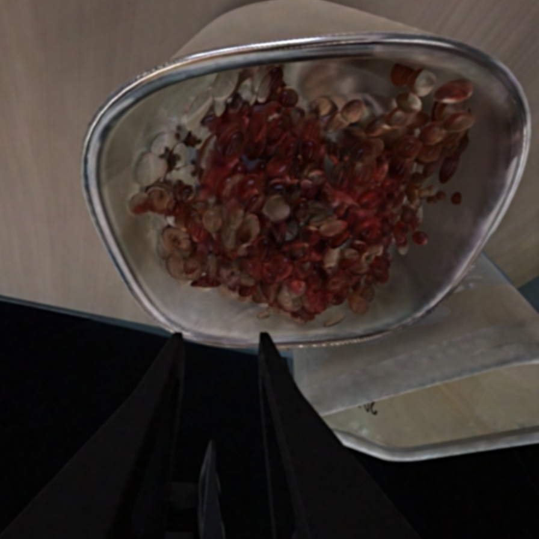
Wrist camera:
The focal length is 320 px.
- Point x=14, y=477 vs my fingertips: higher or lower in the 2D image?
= lower
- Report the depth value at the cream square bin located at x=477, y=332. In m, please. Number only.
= 0.160
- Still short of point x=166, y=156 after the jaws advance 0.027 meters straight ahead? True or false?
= true
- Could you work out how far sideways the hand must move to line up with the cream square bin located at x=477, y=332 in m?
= 0.126 right
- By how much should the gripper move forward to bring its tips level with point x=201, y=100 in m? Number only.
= 0.045
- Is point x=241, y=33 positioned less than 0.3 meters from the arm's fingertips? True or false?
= true
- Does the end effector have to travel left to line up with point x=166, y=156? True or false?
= true
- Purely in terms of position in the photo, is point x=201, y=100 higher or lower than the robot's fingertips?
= higher
